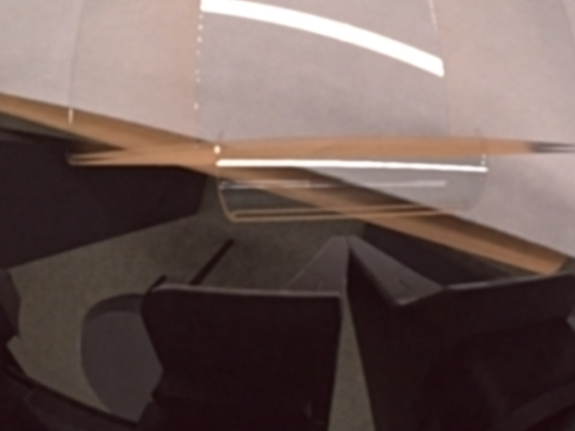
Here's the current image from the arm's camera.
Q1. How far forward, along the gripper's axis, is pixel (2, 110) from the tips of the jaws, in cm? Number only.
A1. 9.1

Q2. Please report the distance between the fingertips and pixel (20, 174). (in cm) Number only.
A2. 32.4

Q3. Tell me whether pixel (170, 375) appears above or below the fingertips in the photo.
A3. below

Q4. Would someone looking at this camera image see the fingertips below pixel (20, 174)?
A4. yes

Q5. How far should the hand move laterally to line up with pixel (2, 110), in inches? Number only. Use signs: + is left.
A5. 12.4

